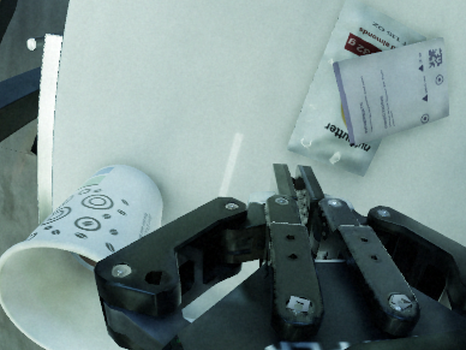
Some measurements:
- the packets at <316, 135> offset left or right of the jaws: 0.027 metres to the right
- the packets at <316, 135> approach depth from fingertips: 0.061 metres
